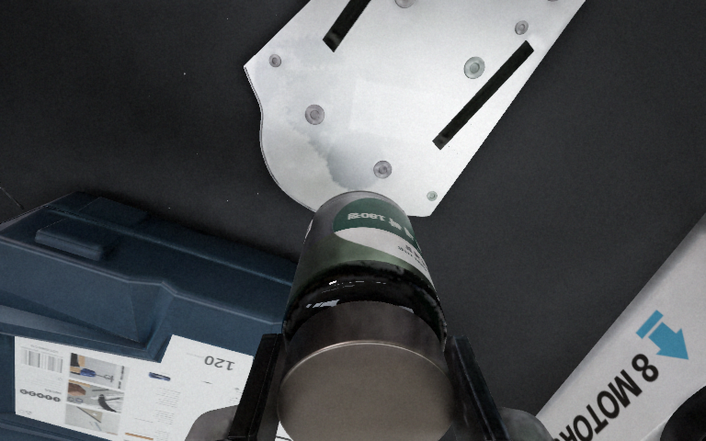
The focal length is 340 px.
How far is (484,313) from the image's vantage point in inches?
14.66

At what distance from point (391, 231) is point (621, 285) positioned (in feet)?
1.127

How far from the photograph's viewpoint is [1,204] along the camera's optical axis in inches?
12.41

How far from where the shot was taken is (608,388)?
1.238 feet

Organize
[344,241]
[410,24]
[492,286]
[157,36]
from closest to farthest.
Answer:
[344,241] < [410,24] < [157,36] < [492,286]

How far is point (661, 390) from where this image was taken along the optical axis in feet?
1.078

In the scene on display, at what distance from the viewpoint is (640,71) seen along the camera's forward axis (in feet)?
0.902

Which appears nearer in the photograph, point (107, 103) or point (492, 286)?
point (107, 103)

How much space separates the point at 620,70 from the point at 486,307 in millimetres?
244

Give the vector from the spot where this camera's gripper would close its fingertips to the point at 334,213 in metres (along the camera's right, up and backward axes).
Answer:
(-0.013, 0.050, -0.045)

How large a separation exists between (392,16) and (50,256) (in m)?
0.289

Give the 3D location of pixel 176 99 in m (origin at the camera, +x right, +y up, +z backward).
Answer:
(-0.144, 0.099, -0.280)

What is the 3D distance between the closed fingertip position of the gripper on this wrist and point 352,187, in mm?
179

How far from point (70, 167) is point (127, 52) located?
117 mm

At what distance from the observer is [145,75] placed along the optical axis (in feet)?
0.894

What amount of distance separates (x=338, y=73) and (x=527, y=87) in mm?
155

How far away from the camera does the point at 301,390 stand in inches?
3.91

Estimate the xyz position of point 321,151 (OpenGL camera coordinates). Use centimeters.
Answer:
(-2.6, 5.6, -27.6)

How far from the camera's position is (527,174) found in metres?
0.309

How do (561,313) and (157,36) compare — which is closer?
(157,36)

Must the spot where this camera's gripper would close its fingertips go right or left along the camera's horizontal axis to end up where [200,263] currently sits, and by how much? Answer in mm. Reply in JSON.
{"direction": "left", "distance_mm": 128}

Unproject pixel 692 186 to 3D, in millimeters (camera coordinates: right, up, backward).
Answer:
(312, 32, -315)

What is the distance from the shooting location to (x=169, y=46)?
0.264m

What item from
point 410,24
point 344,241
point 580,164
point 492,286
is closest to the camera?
point 344,241

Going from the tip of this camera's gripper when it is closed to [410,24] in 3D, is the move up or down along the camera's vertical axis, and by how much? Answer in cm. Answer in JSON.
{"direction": "up", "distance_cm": 18.4}

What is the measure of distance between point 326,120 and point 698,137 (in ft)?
1.053

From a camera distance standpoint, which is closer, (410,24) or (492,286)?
(410,24)
